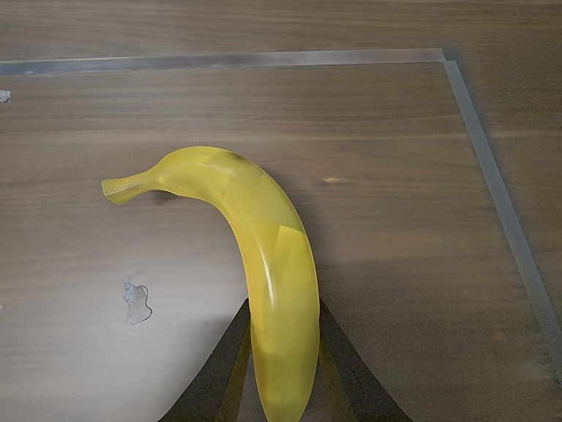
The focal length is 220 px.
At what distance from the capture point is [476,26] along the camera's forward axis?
225 mm

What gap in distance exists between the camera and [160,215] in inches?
6.36

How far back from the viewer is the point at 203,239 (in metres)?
0.156

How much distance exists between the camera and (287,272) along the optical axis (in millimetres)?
100

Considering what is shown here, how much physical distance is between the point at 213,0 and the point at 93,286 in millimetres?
299

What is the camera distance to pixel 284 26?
0.223 m

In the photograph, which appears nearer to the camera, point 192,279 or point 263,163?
point 192,279

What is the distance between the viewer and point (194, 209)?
0.163 m

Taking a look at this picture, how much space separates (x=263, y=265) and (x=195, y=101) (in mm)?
170

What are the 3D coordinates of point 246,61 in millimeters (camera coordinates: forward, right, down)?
(208, -33, -145)

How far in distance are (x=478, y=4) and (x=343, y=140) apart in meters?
0.237

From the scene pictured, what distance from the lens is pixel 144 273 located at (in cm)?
14.9

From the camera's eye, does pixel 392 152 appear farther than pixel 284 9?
No

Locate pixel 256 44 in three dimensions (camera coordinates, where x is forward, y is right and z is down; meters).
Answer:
(0.215, -0.024, -0.166)

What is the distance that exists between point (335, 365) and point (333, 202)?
107 mm

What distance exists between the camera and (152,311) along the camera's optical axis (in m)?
0.142

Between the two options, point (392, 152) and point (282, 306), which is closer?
point (282, 306)
